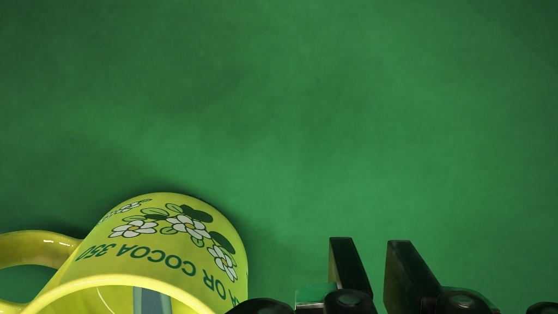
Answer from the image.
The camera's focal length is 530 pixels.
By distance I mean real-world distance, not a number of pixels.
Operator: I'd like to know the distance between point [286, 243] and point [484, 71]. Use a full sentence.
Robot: distance from point [286, 243] to point [484, 71] is roughly 12.8 centimetres
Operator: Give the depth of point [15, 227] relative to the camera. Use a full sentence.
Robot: Along the camera's viewing axis, point [15, 227] is 26.6 centimetres out.
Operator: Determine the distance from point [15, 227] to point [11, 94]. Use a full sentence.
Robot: Measured point to point, point [15, 227] and point [11, 94] are 6.6 centimetres apart.
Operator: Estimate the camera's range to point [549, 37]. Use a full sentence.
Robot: The distance from the camera to point [549, 37] comes out to 25.4 centimetres.
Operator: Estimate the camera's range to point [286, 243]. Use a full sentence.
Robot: Point [286, 243] appears at a camera distance of 27.1 centimetres.
